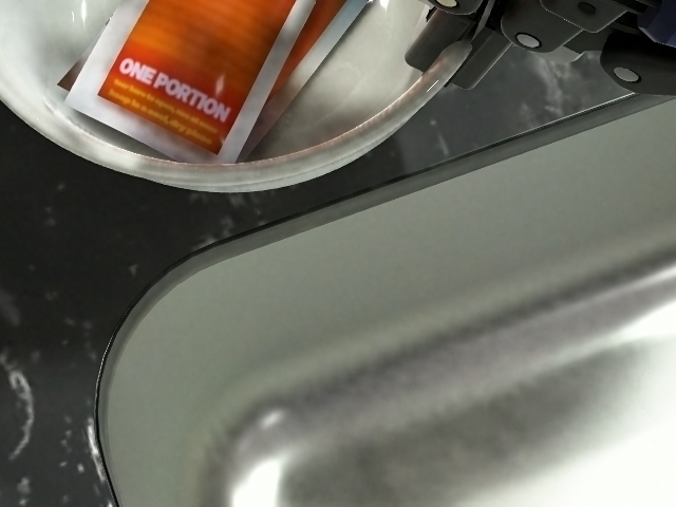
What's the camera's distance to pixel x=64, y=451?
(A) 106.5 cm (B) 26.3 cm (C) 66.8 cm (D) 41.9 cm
(D) 41.9 cm
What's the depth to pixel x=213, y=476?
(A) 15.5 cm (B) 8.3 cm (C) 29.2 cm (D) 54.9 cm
(D) 54.9 cm
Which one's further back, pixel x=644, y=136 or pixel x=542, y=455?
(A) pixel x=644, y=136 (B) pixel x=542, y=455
(B) pixel x=542, y=455
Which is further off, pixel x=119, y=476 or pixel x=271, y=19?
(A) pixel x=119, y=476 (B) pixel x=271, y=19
(A) pixel x=119, y=476
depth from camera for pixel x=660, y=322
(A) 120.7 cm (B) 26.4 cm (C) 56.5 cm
(C) 56.5 cm
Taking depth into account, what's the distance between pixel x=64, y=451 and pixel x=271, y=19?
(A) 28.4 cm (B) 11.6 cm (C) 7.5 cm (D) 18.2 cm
(B) 11.6 cm
